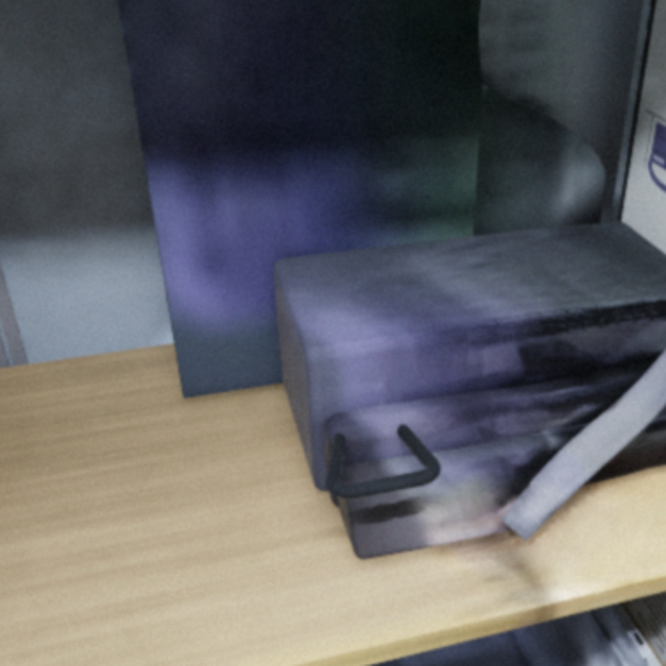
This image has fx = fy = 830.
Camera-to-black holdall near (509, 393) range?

887 mm

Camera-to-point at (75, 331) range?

1204 mm

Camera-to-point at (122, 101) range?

1065 mm

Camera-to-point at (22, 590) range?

825 mm

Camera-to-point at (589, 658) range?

1051 mm

